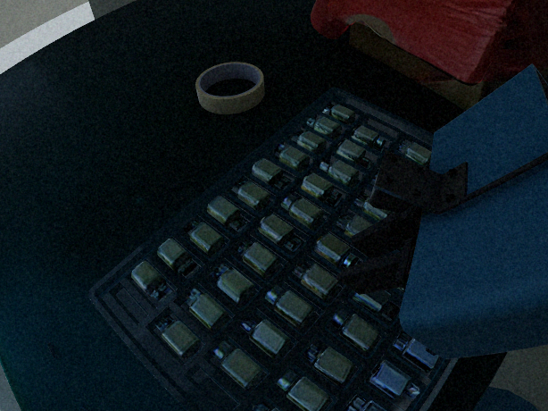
Report the point-to-point distance between the point at x=512, y=341 and the motor seen at x=248, y=376. ~6.8 inches
Does the motor seen at x=248, y=376 fall at a range of less than 20 inches from the camera? Answer yes or no. Yes
How far away does the point at x=350, y=230 sit from the point where this was shot? ~11.8 inches
How far from the camera would you say the point at x=337, y=5 is? ~16.5 inches
